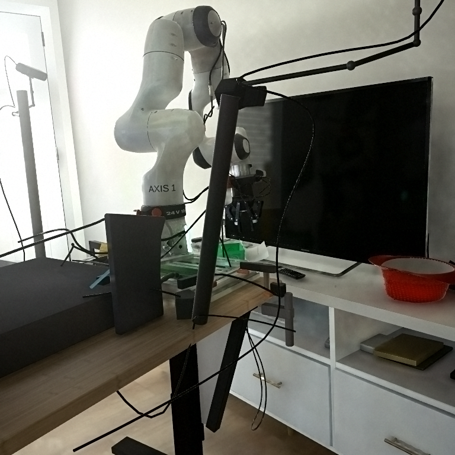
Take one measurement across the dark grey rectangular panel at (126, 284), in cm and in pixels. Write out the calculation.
Physical span ≈ 23.2 cm
Opposite edges: (125, 332), (128, 214)
Span in pixels = √((128 - 125)² + (332 - 214)²) = 118 px
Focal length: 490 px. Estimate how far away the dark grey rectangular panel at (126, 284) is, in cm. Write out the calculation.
Distance from the camera = focal length × physical span / span in pixels = 490 × 23.2 / 118 = 96.3 cm
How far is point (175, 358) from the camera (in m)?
1.39
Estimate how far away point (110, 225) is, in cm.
90.1
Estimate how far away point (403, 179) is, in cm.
148.5
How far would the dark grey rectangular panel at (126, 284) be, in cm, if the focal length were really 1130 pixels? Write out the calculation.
Distance from the camera = focal length × physical span / span in pixels = 1130 × 23.2 / 118 = 222.2 cm
